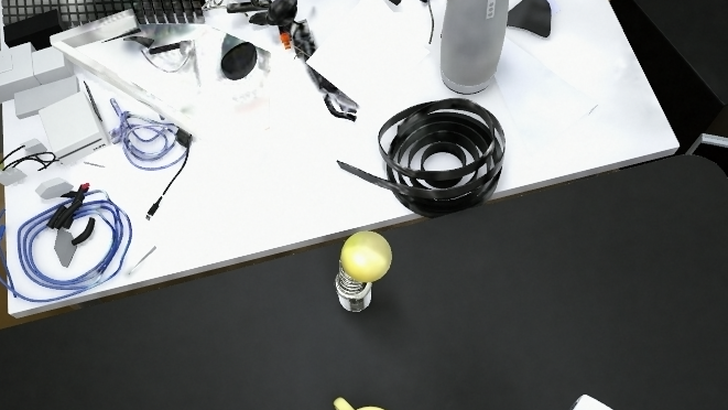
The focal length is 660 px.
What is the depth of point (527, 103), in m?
1.183
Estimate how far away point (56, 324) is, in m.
1.104
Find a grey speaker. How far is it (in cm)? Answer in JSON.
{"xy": [479, 58], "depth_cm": 111.0}
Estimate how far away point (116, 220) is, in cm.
118.3
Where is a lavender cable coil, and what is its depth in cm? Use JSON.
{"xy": [123, 138], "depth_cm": 125.3}
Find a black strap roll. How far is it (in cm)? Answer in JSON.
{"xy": [485, 138], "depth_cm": 114.6}
